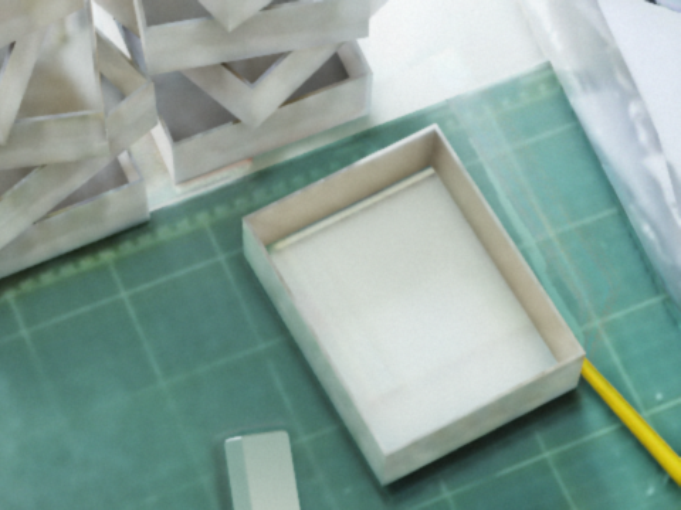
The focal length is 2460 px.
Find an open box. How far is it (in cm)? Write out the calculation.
Location: (402, 380)
Edges: (335, 171), (490, 431)
Apparent size = √((490 − 335)² + (431 − 171)²) = 303 px
Actual size ≈ 14.1 cm
Depth = focal length × actual size / apparent size = 2460 × 14.1 / 303 = 114.5 cm
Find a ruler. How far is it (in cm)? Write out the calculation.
Location: (253, 469)
Edges: (230, 478), (293, 469)
Apparent size = √((293 − 230)² + (478 − 469)²) = 64 px
Actual size ≈ 2.9 cm
Depth = focal length × actual size / apparent size = 2460 × 2.9 / 64 = 111.5 cm
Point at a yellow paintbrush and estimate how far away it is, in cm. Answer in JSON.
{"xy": [667, 454], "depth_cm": 111.2}
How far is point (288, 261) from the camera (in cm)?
116.5
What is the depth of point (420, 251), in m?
1.165
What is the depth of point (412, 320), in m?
1.150
